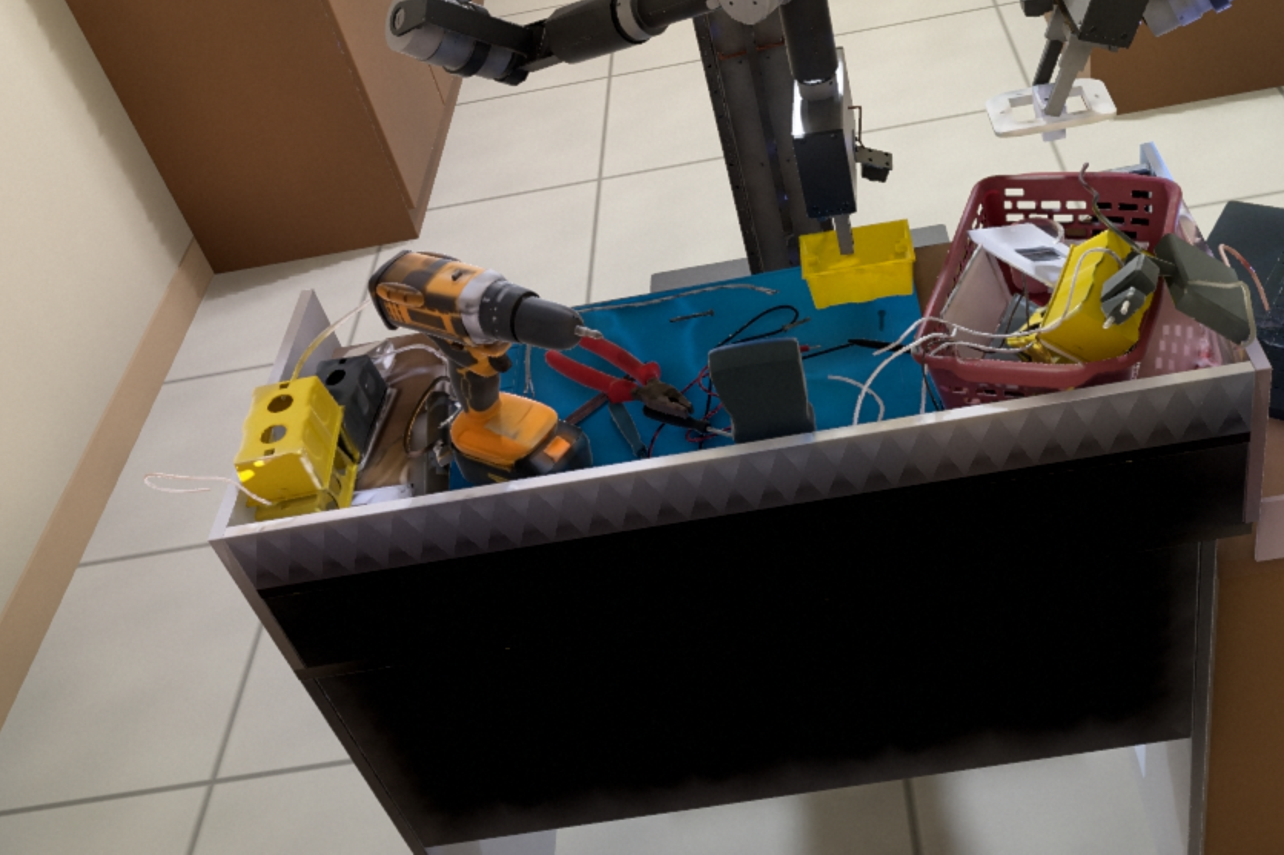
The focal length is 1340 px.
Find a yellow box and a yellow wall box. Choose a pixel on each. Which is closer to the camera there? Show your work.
Yellow box: pixel (298, 459), depth ≈ 113.1 cm
Yellow wall box: pixel (882, 277), depth ≈ 128.4 cm
Depths: 113.1 < 128.4
Answer: yellow box
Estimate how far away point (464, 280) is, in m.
1.056
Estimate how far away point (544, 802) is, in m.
1.373
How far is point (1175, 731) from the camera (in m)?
1.351
